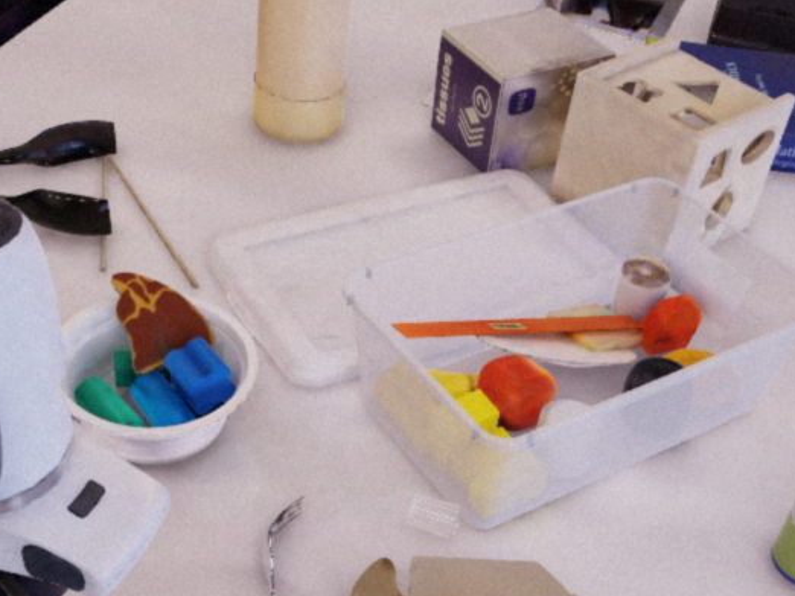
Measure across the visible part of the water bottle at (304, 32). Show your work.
True span: about 8.9 cm
Opposite edges: (257, 30), (348, 35)
Span in pixels = sqrt((348 - 257)^2 + (35 - 30)^2) = 91 px
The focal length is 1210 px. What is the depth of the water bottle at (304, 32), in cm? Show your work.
Depth = focal length * true span / span in pixels = 1210 * 8.9 / 91 = 118.3 cm
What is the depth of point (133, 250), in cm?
108.5
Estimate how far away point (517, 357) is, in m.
0.924
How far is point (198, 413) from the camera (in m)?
0.892
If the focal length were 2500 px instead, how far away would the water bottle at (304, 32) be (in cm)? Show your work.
Depth = focal length * true span / span in pixels = 2500 * 8.9 / 91 = 244.5 cm
